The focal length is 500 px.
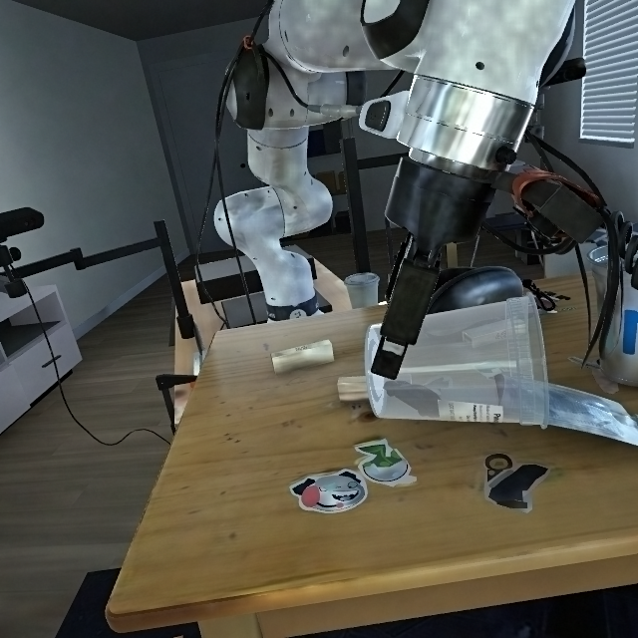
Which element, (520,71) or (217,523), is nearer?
(520,71)

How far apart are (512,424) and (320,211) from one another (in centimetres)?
69.8

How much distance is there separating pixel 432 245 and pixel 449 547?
20.9cm

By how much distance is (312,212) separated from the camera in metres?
1.031

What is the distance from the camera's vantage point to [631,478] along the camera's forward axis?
36.7 centimetres

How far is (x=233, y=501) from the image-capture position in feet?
1.341

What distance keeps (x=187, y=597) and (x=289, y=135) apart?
727 mm

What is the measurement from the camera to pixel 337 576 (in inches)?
12.82

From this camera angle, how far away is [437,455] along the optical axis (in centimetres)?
42.4

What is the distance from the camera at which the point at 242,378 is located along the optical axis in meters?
0.618

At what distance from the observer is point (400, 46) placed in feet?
1.216

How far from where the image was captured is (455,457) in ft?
1.373

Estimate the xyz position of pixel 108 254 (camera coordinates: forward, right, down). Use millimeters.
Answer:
(1312, -554, -169)

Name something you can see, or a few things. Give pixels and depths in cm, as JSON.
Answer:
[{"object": "wooden block", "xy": [296, 357], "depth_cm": 60.8}, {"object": "tub", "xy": [363, 291], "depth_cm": 126.0}, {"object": "transparent container", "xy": [439, 379], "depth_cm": 39.5}]

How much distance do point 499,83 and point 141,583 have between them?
0.409 meters

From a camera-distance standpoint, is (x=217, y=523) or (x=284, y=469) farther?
(x=284, y=469)

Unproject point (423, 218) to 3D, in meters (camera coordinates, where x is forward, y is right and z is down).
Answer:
(0.361, 0.075, -0.072)

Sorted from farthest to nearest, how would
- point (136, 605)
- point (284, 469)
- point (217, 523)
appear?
point (284, 469) > point (217, 523) > point (136, 605)
